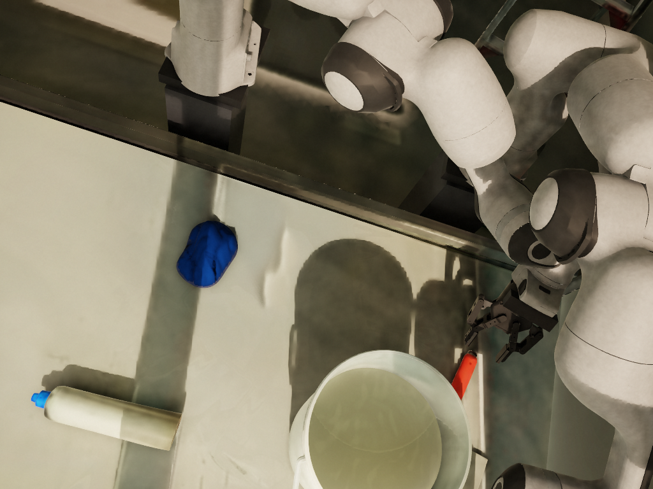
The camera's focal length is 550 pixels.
Input: How far off is the white bottle located at column 127, row 425 from the blue cloth located at column 213, row 241?
A: 36.2 cm
B: 52.2 cm
C: 25.0 cm
Output: A: 36.2 cm
Input: How far off is the red handled scraper located at column 471, row 363 from point column 525, row 479?
A: 66.2 cm
B: 25.3 cm
C: 40.9 cm
D: 106.9 cm
Output: C: 40.9 cm
Input: How far off is point column 599, row 98 from point column 589, row 86?
A: 6.1 cm
B: 3.7 cm
Output: B: 3.7 cm
Input: How far off is point column 497, row 316 from point column 651, row 235?
A: 20.8 cm
B: 83.1 cm
C: 10.4 cm
D: 41.6 cm
Output: D: 41.6 cm
Input: How far off is point column 337, row 2 from point column 398, row 28?
A: 8.7 cm
B: 4.5 cm
Output: A: 8.7 cm
Input: Say which is more distant from the camera: the white bottle located at column 127, row 425 or the red handled scraper located at column 471, row 363.
A: the white bottle
B: the red handled scraper
Output: B: the red handled scraper
